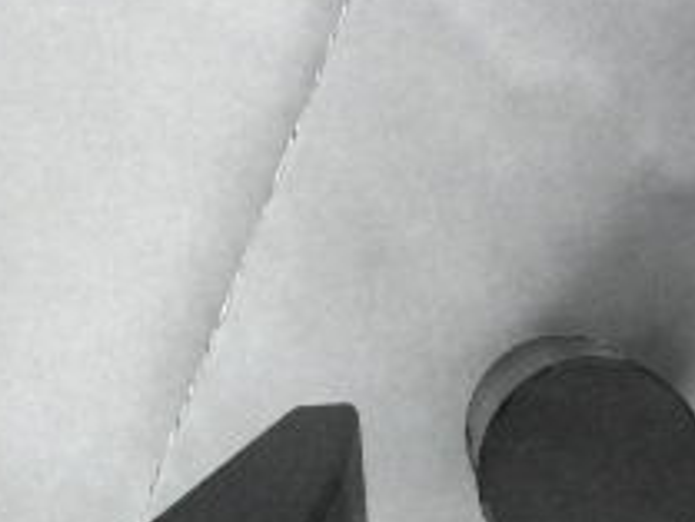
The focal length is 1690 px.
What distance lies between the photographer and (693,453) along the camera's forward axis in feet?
0.374

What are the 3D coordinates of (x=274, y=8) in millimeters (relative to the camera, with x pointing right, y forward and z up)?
(-7, 166, 25)

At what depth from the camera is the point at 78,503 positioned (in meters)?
0.166

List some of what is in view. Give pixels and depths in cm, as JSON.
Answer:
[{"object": "grey cylinder peg", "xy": [620, 447], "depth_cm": 11.4}]

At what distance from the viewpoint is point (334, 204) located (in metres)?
0.152

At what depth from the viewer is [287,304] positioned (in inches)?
5.97

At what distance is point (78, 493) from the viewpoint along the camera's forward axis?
6.55 inches

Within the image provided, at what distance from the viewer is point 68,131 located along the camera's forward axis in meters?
0.167

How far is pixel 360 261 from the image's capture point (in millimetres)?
151

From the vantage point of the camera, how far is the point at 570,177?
0.493 ft

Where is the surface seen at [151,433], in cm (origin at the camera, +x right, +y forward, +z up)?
(-1.8, 16.6, -1.6)
